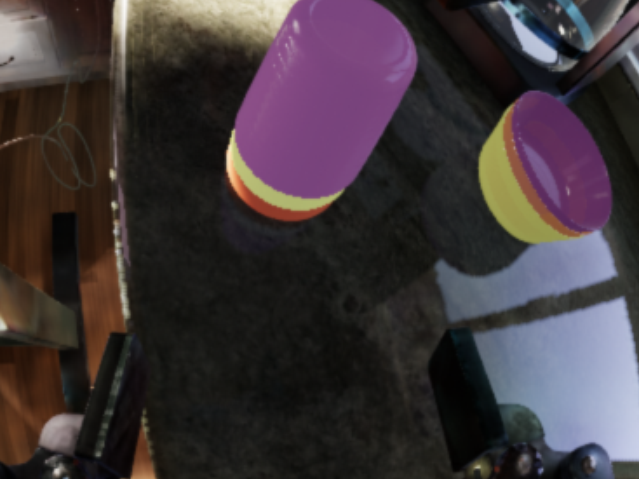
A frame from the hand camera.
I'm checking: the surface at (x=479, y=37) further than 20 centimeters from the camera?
Yep
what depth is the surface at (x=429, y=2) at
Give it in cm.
34.9 centimeters
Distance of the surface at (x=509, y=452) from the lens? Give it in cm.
7.5 centimeters
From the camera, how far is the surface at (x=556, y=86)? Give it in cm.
33.6 centimeters
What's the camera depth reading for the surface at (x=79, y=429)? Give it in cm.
7.4 centimeters
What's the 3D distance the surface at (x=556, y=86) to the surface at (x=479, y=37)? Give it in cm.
10.0 centimeters
